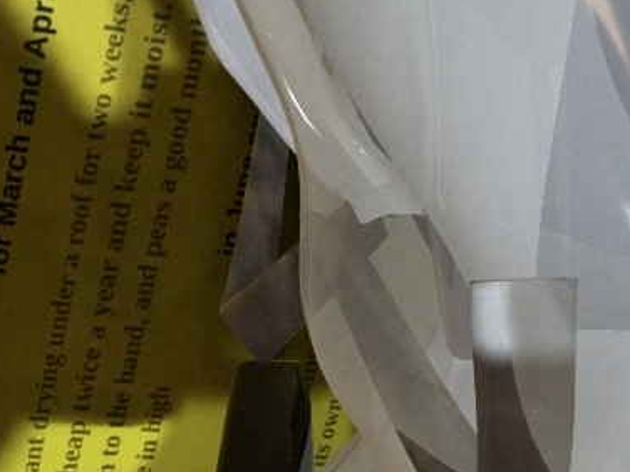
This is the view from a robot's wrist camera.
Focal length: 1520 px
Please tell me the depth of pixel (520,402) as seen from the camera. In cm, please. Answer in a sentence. Measured from the camera, pixel (520,402) is 12.5 cm away.
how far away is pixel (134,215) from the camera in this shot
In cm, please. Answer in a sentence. Pixel (134,215) sits 17.7 cm from the camera.
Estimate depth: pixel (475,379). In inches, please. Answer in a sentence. The depth of pixel (475,379) is 4.9 in.
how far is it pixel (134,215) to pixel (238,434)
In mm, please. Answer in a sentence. In the real scene, pixel (134,215) and pixel (238,434) are separated by 44 mm, point to point.
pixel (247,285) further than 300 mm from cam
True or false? false
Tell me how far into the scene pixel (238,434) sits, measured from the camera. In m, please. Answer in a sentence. In this image, the depth of pixel (238,434) is roughly 0.141 m.
